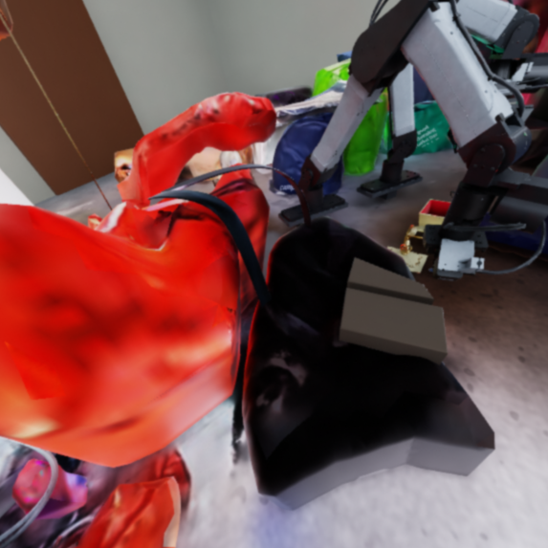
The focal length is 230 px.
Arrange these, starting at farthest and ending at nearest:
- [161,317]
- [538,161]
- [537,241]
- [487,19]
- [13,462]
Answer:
[538,161] > [487,19] > [537,241] > [13,462] > [161,317]

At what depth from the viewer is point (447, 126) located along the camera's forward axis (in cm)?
110.3

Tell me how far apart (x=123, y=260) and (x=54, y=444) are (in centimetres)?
16.3

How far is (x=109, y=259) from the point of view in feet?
0.54

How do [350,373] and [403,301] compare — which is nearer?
[350,373]

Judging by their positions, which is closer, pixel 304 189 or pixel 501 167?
pixel 501 167

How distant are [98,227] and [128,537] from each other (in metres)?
0.34

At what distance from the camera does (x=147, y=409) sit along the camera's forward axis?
0.21 meters

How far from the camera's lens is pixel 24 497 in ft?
0.86

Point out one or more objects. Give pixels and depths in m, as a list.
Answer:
- red plastic bag (23, 290): 0.138 m
- grey box (383, 306): 0.245 m
- black bag (312, 425): 0.202 m

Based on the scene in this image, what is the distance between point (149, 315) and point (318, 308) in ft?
0.68

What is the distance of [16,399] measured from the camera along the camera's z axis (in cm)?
14.0

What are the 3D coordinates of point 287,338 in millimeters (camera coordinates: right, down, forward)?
(17, 80, 273)

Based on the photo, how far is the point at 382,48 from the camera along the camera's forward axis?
375 mm

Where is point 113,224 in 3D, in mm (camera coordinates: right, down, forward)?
(-167, -49, 245)

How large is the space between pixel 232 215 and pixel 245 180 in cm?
8.5

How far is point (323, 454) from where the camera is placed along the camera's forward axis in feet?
0.67

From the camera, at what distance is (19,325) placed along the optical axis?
142 millimetres
